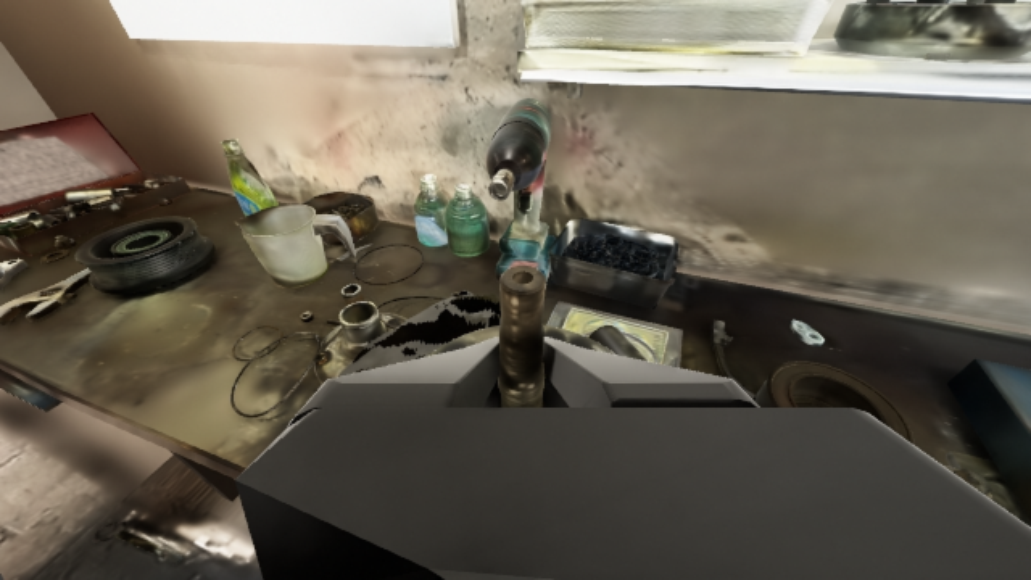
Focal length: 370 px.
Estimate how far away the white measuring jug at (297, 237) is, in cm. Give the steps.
True size ≈ 10.8 cm
Edges: (259, 260), (333, 216)
Size in pixels = √((333 − 259)² + (260 − 216)²) = 86 px
Distance from the camera = focal length × true size / size in pixels = 370 × 10.8 / 86 = 46.5 cm
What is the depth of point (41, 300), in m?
0.480
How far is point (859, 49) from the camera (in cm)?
25.9
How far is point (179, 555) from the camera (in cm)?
100.3
